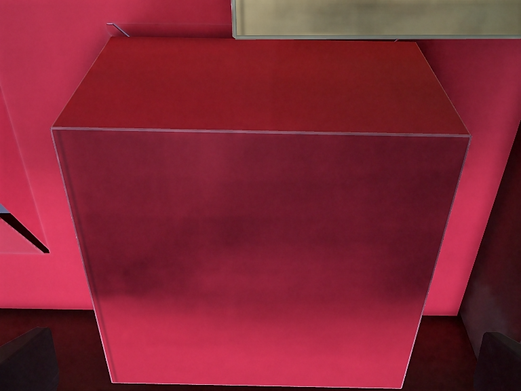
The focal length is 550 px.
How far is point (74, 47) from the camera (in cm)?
14.5
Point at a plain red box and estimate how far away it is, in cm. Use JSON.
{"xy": [237, 172], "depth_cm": 10.8}
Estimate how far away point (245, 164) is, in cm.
10.7
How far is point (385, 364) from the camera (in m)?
0.144
